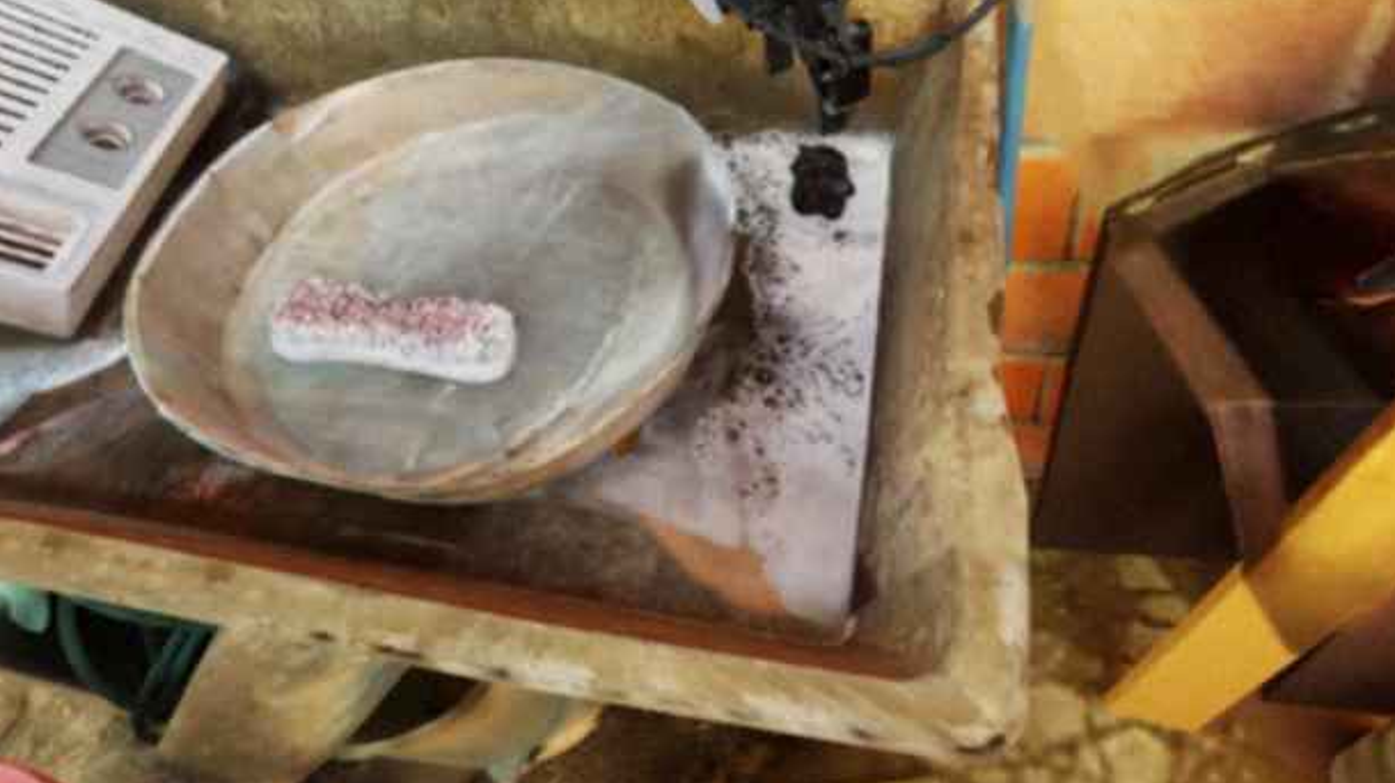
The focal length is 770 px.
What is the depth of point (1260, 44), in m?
0.665
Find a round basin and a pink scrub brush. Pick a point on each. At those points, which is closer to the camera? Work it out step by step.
Round basin: at (534, 175), depth ≈ 66.0 cm
Pink scrub brush: at (477, 330), depth ≈ 51.7 cm
Depths: 51.7 < 66.0
Closer: pink scrub brush
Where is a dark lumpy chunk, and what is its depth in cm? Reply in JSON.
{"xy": [828, 163], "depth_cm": 65.1}
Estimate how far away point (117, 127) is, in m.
0.622
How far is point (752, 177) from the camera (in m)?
0.693
